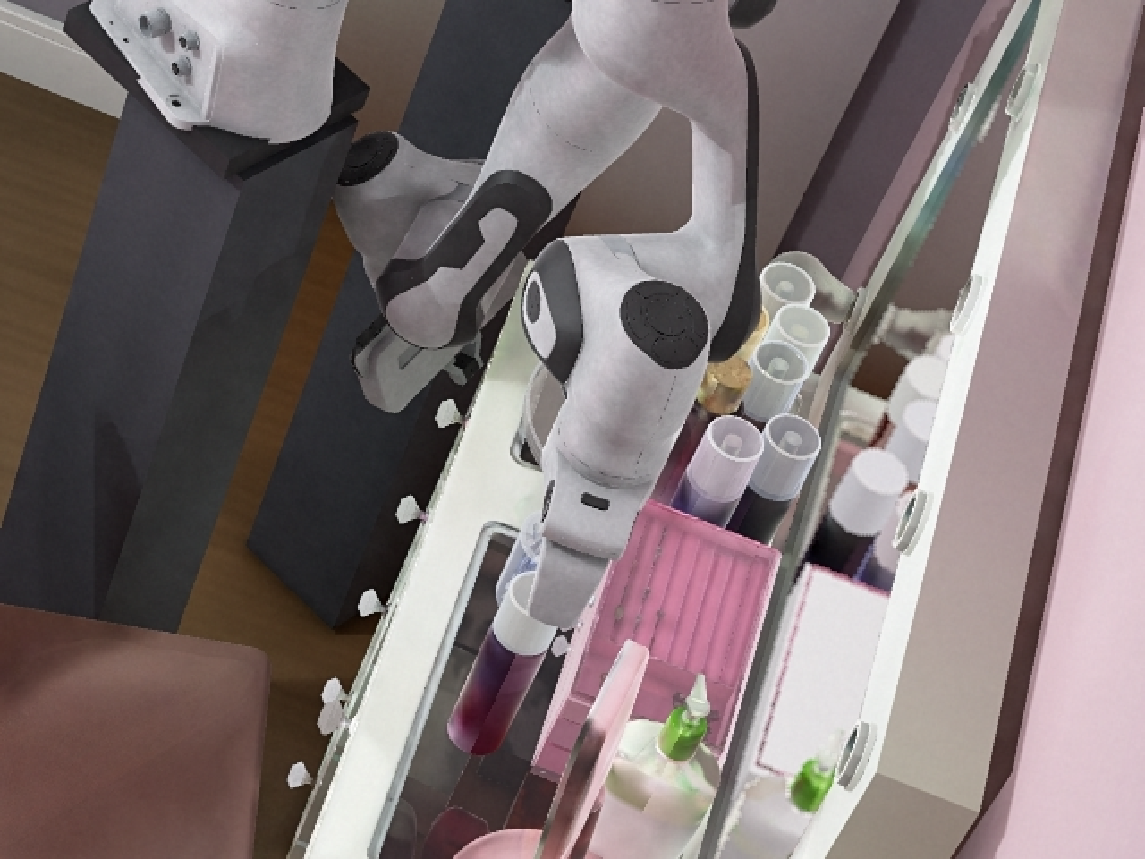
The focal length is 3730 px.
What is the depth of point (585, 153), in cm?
311.2
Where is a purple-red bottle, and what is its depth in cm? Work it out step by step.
Location: (496, 670)
Opposite edges: (465, 682), (518, 706)
Apparent size = sqrt((518 - 465)^2 + (706 - 682)^2) = 58 px
Physical size ≈ 4.7 cm
Depth = focal length * physical size / apparent size = 3730 * 4.7 / 58 = 302.3 cm
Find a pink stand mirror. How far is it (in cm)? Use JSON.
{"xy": [562, 834], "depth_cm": 275.3}
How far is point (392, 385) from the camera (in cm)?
344.7
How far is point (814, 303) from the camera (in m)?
3.305
